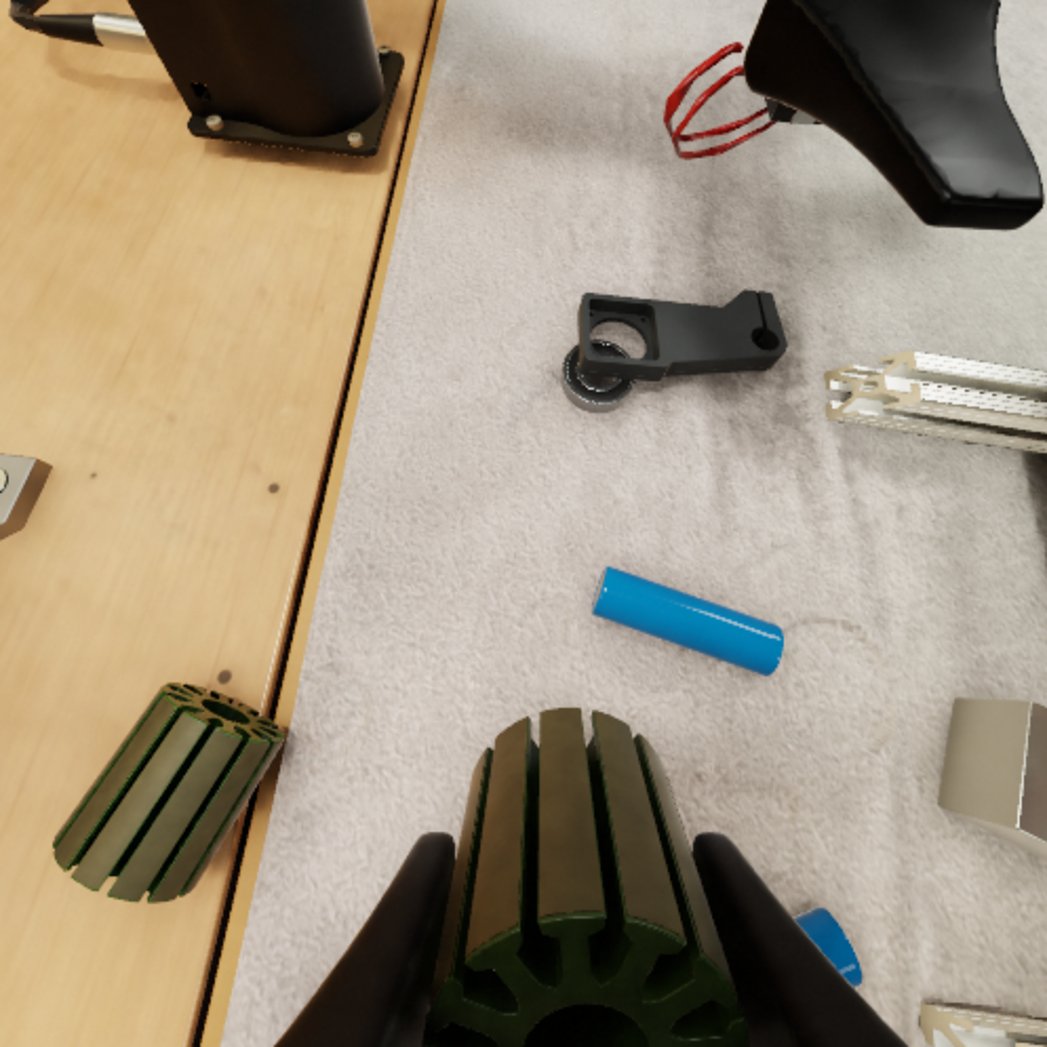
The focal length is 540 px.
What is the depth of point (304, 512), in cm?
21.4
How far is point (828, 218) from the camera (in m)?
0.285
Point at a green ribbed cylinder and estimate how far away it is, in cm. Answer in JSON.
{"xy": [561, 1001], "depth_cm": 6.4}
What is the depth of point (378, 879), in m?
0.167
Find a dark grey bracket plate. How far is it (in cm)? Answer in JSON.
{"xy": [710, 338], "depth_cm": 23.1}
